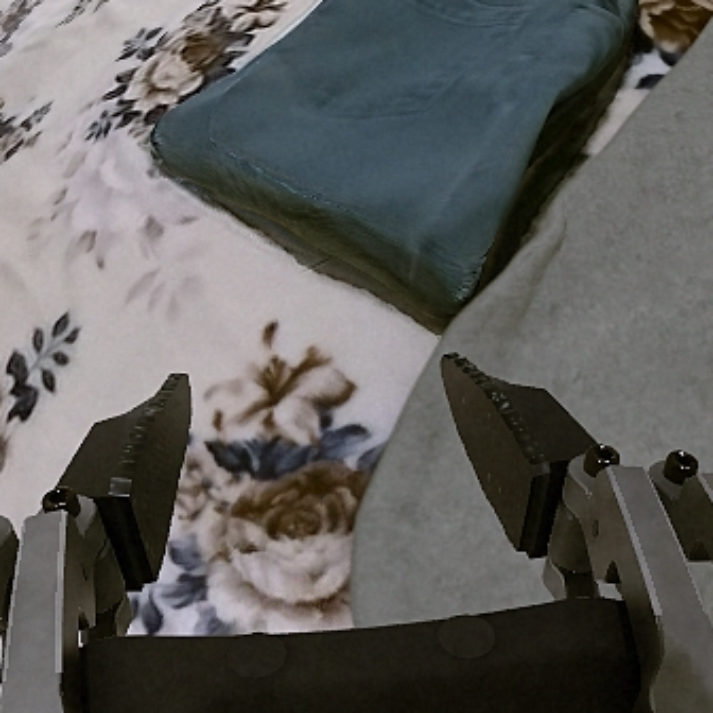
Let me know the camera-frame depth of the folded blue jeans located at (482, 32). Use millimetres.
About 296 millimetres from the camera.
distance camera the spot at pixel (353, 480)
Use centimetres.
About 26.6 centimetres.
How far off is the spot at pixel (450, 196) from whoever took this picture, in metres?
I'd estimate 0.249 metres.
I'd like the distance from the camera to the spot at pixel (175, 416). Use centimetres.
Somewhere near 10.7 centimetres.
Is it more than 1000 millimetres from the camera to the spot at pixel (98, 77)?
No.
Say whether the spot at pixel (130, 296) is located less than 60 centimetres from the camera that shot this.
Yes.
